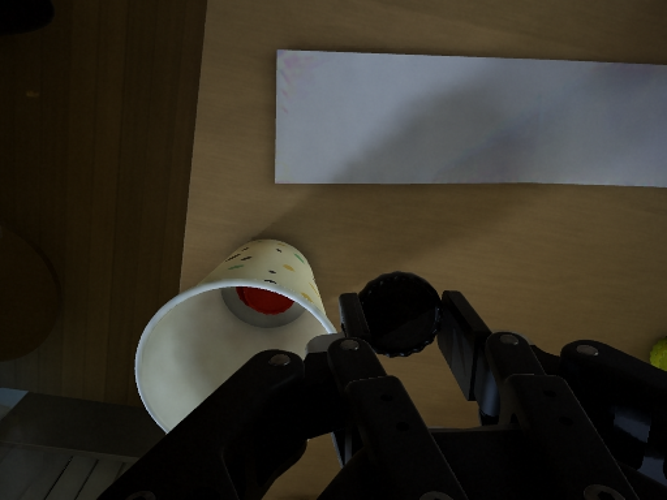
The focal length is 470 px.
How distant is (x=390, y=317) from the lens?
169 mm

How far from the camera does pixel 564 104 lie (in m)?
0.28

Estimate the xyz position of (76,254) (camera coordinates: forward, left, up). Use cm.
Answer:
(106.3, 57.8, -1.0)

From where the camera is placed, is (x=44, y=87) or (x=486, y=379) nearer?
(x=486, y=379)

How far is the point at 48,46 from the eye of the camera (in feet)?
3.05

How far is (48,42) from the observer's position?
928 millimetres

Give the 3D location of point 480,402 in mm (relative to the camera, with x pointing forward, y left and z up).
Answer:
(132, -41, -43)

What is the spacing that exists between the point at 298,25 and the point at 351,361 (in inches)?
8.45

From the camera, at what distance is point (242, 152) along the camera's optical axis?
28.6 cm

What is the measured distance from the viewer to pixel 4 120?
3.178ft

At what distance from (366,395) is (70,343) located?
122.8cm

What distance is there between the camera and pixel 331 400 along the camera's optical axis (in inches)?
4.74

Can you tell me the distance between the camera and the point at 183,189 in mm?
1029

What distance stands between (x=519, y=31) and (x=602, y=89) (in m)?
0.06

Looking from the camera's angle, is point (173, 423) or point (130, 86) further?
point (130, 86)

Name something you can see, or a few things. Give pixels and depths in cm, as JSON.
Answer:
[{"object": "long white strip", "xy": [322, 98], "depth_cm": 27.5}]

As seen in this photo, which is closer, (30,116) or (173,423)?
(173,423)

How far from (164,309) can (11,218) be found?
105.5 cm
